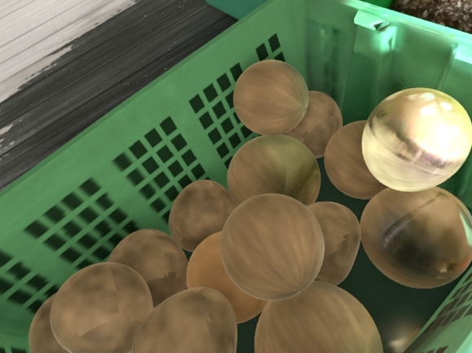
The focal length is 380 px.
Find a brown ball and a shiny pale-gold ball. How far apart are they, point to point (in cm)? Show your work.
Brown ball: at (280, 232), depth ≈ 33.4 cm
Shiny pale-gold ball: at (416, 119), depth ≈ 36.5 cm
Difference across the image ≈ 16.9 cm
Depth difference = 36.5 - 33.4 = 3.1 cm
Distance = √(difference across the image² + depth difference²) = √(16.9² + 3.1²) = 17.2 cm
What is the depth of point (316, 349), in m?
0.328
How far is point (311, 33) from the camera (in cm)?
54.5
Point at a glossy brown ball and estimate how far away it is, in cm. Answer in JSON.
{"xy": [420, 255], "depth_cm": 38.4}
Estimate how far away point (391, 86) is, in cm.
48.4
